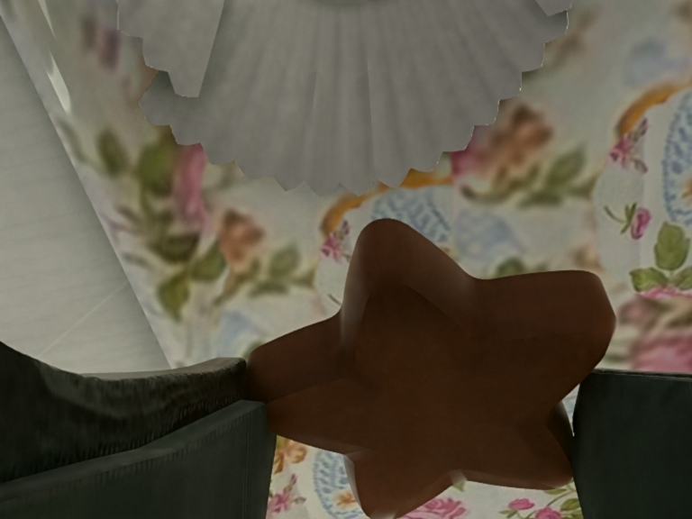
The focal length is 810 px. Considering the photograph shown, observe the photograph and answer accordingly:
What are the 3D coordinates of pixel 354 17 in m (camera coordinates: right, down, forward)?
(0.001, -0.041, 0.135)

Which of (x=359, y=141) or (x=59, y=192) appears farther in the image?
(x=59, y=192)

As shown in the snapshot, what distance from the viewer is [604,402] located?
3.99 inches

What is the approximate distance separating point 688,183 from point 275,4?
3.47 inches

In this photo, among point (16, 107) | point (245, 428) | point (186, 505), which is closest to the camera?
point (186, 505)

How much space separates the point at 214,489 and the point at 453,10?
8.6 centimetres

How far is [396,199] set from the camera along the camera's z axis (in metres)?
0.162

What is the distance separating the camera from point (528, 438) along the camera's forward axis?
4.28 inches

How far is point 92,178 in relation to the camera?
0.480ft

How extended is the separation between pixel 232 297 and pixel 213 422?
0.315ft

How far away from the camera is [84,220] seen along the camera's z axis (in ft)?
0.561

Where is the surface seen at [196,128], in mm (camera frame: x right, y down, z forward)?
(-22, -20, 121)

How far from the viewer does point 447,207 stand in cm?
16.3

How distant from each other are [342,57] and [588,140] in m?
0.052

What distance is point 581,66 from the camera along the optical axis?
0.475 feet

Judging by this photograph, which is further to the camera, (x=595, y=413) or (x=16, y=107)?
(x=16, y=107)

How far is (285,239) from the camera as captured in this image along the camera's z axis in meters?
0.168
